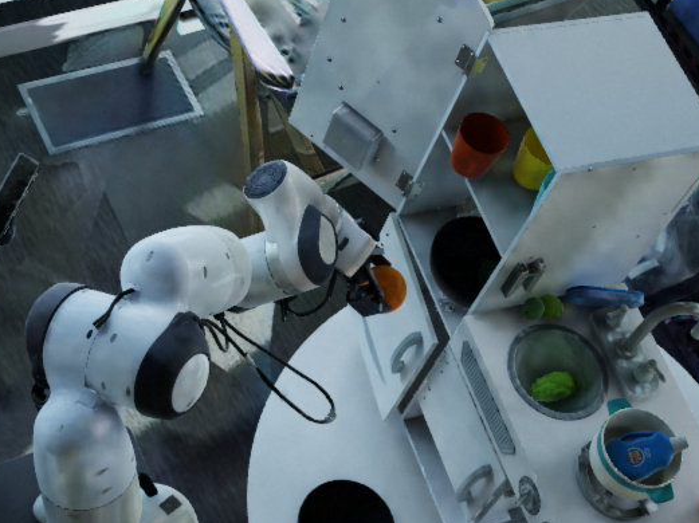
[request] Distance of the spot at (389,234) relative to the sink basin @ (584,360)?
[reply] 0.40 meters
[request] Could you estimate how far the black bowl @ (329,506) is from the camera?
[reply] 2.37 meters
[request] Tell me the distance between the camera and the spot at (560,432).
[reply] 2.04 meters
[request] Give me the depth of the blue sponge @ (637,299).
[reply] 2.14 meters
